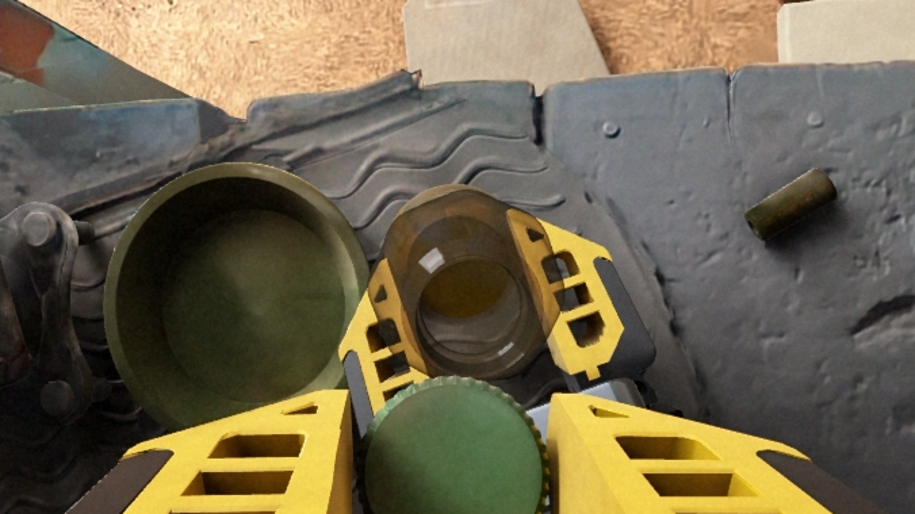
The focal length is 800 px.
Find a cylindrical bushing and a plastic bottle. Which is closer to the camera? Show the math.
Cylindrical bushing: pixel (814, 188), depth ~ 33.3 cm
Plastic bottle: pixel (456, 260), depth ~ 16.7 cm
Compare the depths: 16.7 < 33.3
Closer to the camera: plastic bottle
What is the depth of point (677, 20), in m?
1.332
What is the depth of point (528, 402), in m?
0.372
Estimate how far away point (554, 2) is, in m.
1.335
